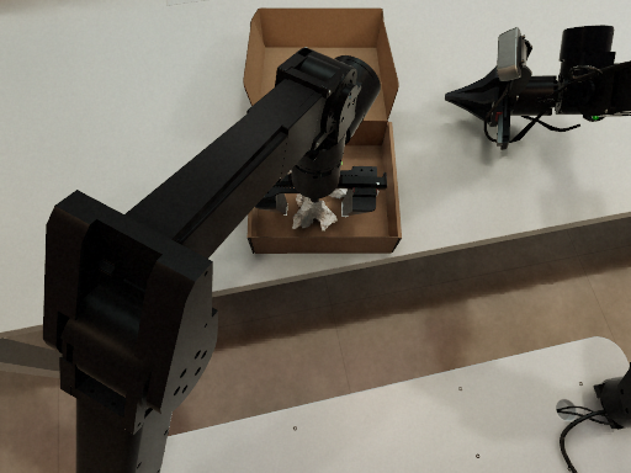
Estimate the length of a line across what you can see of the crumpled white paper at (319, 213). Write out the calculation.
Physical size ≈ 5.8 cm
Edges: (298, 211), (336, 215)
Apparent size = √((336 - 298)² + (215 - 211)²) = 38 px
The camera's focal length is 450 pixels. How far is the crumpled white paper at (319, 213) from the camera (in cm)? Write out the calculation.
Distance from the camera = focal length · physical size / apparent size = 450 · 5.8 / 38 = 68.7 cm
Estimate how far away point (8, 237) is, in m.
0.656
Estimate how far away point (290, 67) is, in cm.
35.7
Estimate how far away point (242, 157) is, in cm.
28.5
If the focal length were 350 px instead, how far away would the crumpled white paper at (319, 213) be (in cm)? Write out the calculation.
Distance from the camera = focal length · physical size / apparent size = 350 · 5.8 / 38 = 53.4 cm
